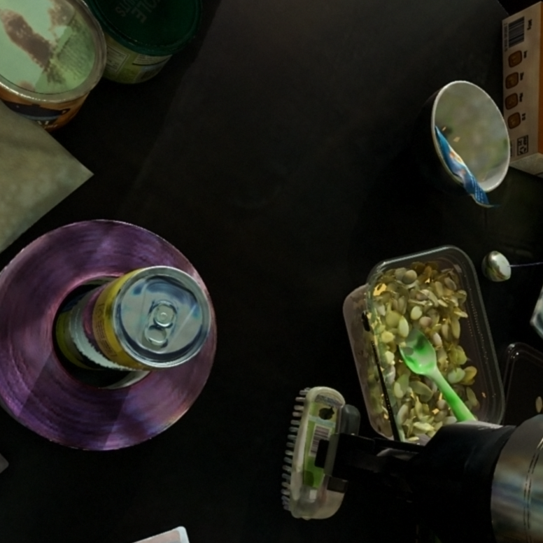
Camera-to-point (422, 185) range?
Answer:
62.9 cm.
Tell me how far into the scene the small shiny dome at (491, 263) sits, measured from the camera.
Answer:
63.5 cm.
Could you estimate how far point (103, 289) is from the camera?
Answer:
32.6 cm.
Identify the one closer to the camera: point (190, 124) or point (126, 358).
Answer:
Point (126, 358).
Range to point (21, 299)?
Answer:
36.3 cm.
